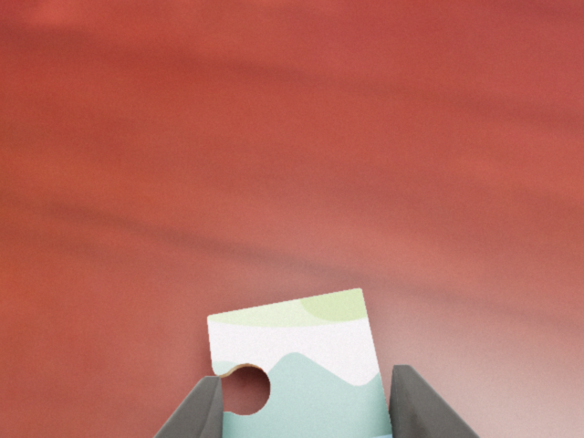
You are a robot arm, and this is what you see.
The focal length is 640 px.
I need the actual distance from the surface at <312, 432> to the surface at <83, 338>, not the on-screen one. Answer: around 7 cm
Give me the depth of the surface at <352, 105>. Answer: around 17 cm
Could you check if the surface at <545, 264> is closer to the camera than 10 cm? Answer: no
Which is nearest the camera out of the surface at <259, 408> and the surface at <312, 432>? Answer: the surface at <312, 432>
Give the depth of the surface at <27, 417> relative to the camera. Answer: around 14 cm
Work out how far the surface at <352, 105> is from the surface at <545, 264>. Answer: around 6 cm
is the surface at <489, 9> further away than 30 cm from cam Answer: no
